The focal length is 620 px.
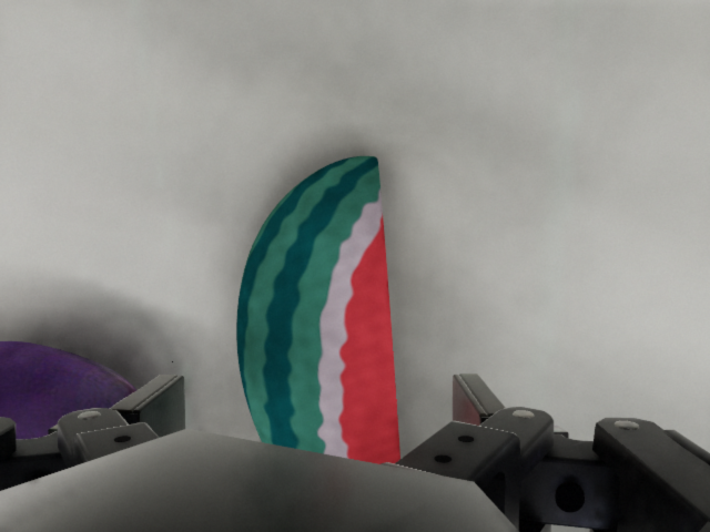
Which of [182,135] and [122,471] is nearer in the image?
[122,471]

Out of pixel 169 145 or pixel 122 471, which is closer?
pixel 122 471

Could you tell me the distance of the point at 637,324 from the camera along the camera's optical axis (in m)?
0.22

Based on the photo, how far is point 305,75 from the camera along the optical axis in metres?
0.19

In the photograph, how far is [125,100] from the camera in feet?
0.64

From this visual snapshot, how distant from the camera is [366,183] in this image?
7.16 inches

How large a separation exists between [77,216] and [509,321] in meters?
0.15

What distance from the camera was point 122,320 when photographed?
0.720ft

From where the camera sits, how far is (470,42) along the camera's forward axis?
191mm

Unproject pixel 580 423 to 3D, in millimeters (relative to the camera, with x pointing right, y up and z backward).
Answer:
(85, -59, -234)

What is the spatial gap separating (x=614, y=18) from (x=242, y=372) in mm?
158

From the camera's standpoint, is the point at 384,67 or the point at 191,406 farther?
the point at 191,406

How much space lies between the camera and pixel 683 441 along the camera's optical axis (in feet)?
0.36

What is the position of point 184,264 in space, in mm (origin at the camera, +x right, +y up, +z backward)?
(-58, 1, -213)

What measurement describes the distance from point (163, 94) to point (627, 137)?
0.15 metres

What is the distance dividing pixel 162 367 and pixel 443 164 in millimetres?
123

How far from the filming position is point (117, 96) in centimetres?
19.6
